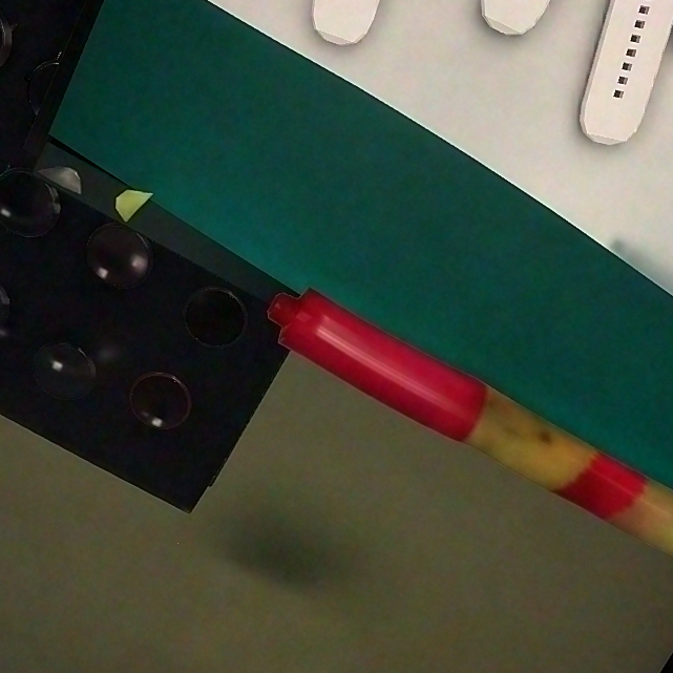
**Question:** Depth-wise, which is further back, the surface at (651, 267) or the surface at (141, 468)? Tell me briefly.
**Answer:** The farther one is the surface at (141, 468).

**Question:** What's the camera depth reading for the surface at (343, 71)? In cm, please. Tell me briefly.
**Answer:** It's roughly 22.0 cm from the lens.

**Question:** which is deeper the surface at (259, 344) or the surface at (650, 235)
Tell me briefly.
**Answer:** It's the surface at (259, 344).

**Question:** What's the distance from my viewpoint to the surface at (128, 219)? In cm, please. Tell me briefly.
**Answer:** 24.8 cm, roughly.

**Question:** From where this photo was taken, how far away is the surface at (581, 137)? In cm, please. Tell me briefly.
**Answer:** 22.1 cm or so.

**Question:** What's the length of the vector from the surface at (650, 235) to the surface at (343, 71)? In cm, please. Tell me briefly.
**Answer:** That's roughly 12.2 cm.

